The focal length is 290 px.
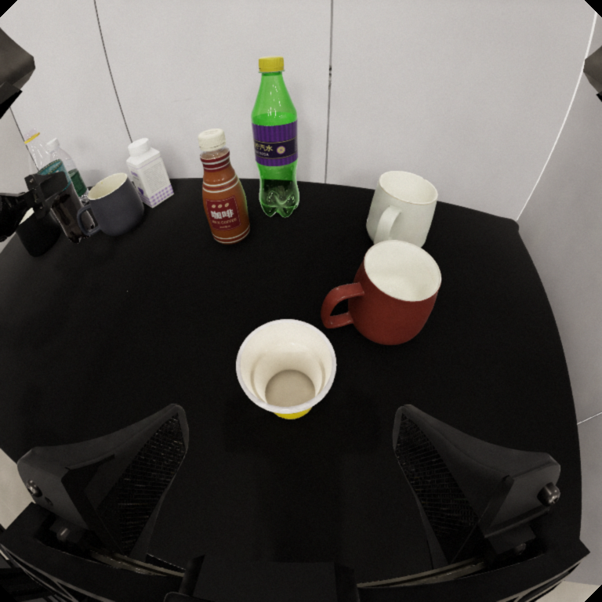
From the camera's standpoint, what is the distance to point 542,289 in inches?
13.98

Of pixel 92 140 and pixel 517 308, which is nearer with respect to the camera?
pixel 517 308

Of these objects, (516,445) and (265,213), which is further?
(265,213)

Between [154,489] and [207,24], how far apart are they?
0.538 m

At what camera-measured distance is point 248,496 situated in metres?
0.218

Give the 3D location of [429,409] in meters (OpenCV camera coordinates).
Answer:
(0.134, 0.114, 0.264)

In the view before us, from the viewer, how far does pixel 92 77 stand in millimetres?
325

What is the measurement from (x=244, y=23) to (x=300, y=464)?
573 millimetres

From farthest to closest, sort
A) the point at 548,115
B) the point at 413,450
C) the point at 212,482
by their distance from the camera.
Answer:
the point at 548,115 > the point at 212,482 > the point at 413,450

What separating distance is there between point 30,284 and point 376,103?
27.36 inches

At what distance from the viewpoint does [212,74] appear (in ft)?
1.146

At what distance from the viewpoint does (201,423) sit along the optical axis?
25.8 centimetres

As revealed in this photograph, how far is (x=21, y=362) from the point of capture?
282mm

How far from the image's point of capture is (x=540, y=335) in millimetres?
307

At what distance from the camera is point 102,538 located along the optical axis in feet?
0.141

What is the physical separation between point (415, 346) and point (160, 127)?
22.62 inches

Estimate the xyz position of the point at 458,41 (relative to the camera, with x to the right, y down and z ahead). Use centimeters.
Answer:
(22.5, -37.0, 23.9)
